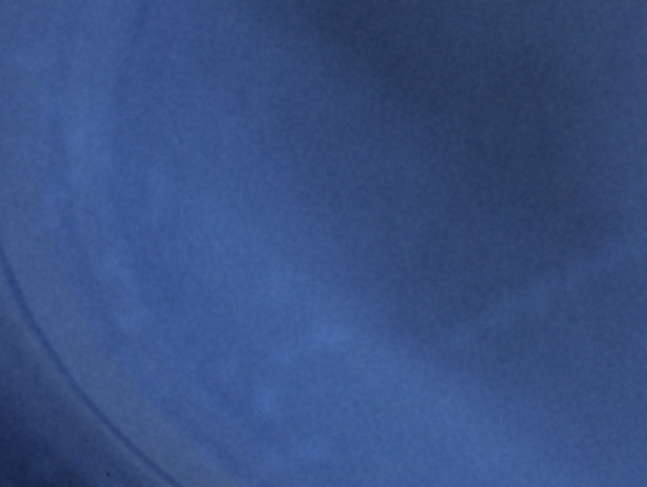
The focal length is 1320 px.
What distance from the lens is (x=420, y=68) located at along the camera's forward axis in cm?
16.3

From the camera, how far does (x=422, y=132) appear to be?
17.0 centimetres

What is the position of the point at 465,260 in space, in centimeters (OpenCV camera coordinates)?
(2.0, 0.2, 18.5)

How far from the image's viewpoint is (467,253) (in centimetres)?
18.4

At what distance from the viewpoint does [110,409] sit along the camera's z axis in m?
0.215

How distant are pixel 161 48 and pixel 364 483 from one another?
3.65 inches

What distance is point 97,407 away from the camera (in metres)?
0.214

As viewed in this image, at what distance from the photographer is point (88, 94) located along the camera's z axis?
17.2 cm

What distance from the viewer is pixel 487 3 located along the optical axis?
155 mm

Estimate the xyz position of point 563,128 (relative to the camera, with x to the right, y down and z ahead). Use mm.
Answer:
(31, -15, 167)

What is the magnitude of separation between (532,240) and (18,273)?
0.074 m

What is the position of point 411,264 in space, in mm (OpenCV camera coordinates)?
(13, 3, 187)

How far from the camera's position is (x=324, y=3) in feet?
0.517

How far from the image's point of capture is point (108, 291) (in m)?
0.198
